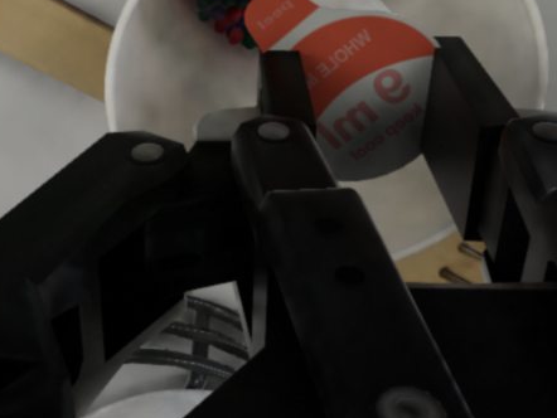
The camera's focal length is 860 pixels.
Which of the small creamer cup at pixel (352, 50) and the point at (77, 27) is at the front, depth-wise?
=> The small creamer cup at pixel (352, 50).
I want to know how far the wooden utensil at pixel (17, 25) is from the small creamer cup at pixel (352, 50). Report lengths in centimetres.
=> Approx. 15.0 cm.
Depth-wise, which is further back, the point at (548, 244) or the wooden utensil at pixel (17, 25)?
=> The wooden utensil at pixel (17, 25).
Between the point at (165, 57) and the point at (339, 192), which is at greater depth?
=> The point at (165, 57).
